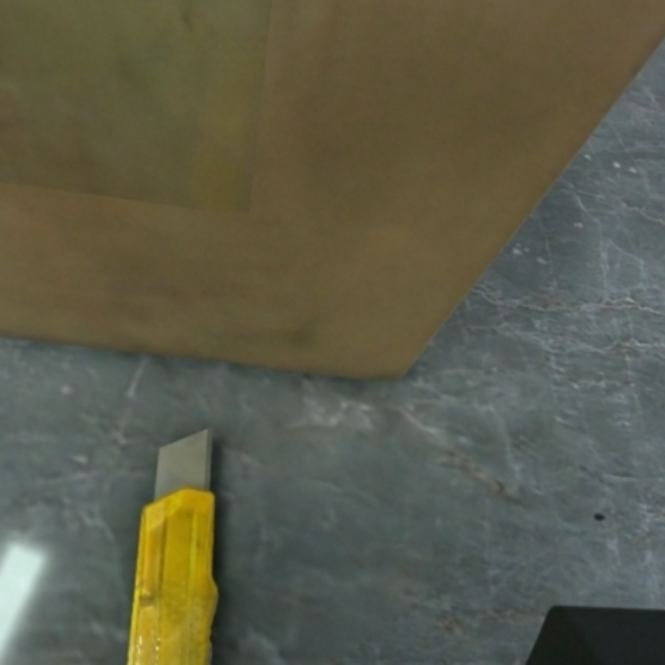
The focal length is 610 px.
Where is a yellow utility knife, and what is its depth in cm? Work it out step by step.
Location: (157, 621)
Opposite edges: (138, 543), (211, 550)
Apparent size = sqrt((211 - 138)^2 + (550 - 543)^2) = 73 px
Physical size: about 2.2 cm
Depth = focal length * physical size / apparent size = 610 * 2.2 / 73 = 18.4 cm
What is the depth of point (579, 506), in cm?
21.0
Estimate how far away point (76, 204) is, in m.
0.15
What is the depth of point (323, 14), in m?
0.10
